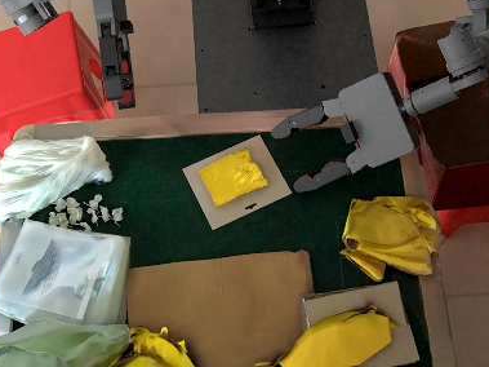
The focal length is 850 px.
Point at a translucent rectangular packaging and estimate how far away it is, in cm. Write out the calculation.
Location: (62, 268)
Opposite edges: (9, 257), (95, 280)
Span in the image = sqrt((95 - 9)**2 + (280 - 257)**2) = 89 px
Actual span ~ 19.1 cm
Depth = focal length * actual span / span in the image = 850 * 19.1 / 89 = 182.4 cm
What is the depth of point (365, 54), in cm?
244.9
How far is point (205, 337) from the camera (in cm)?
175.0
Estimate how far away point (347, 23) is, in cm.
249.8
